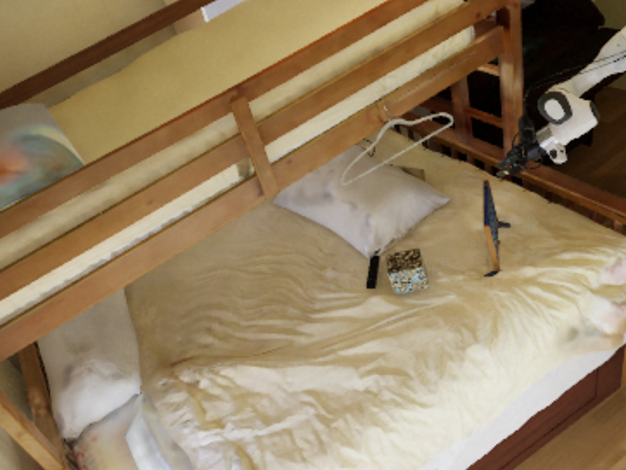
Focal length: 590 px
In this picture, how far from the camera is the spot at pixel (x=71, y=353)? Reply in plain English. -> The depth is 2.25 meters.
Please tell me the depth of the spot at pixel (x=101, y=64) as seen from the camera. Reply in plain English. -> Looks like 2.47 meters.
which is nearer, the spot at pixel (x=163, y=458) or the spot at pixel (x=331, y=201)
Reply in plain English. -> The spot at pixel (x=163, y=458) is closer to the camera.
Which is nearer to us in this shot, the spot at pixel (x=364, y=118) or the spot at pixel (x=140, y=152)? Reply in plain English. -> The spot at pixel (x=140, y=152), it seems.
How far does the spot at pixel (x=101, y=64) sit from the spot at pixel (x=331, y=201)? Reply in plain English. -> The distance is about 1.17 meters.
